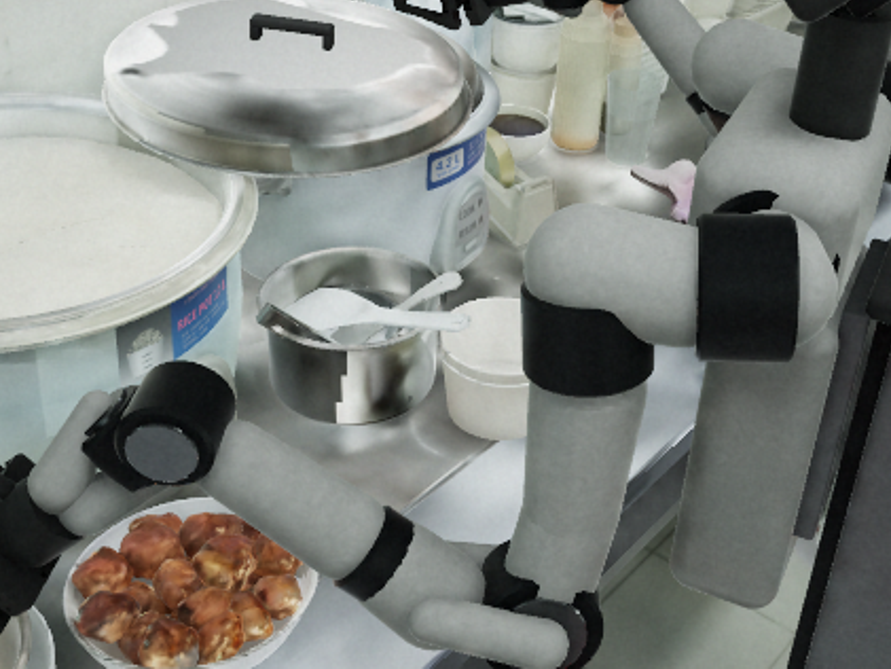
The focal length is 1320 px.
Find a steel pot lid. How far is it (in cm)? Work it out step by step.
Location: (282, 111)
Edge pixels: (103, 84), (469, 84)
Apparent size = 469 - 103 = 366 px
Actual size ≈ 38.1 cm
Distance from the camera = focal length · actual size / apparent size = 1320 · 38.1 / 366 = 137.4 cm
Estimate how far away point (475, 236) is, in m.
1.621
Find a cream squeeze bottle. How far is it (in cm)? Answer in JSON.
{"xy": [580, 32], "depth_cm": 190.6}
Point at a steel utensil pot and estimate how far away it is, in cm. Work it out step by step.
Location: (299, 384)
Edge pixels: (269, 375), (433, 377)
Apparent size = √((433 - 269)² + (377 - 375)²) = 164 px
Actual size ≈ 17.5 cm
Distance from the camera = focal length · actual size / apparent size = 1320 · 17.5 / 164 = 140.9 cm
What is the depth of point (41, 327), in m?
1.085
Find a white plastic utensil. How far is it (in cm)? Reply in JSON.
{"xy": [314, 310], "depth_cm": 144.3}
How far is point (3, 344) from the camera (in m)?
1.067
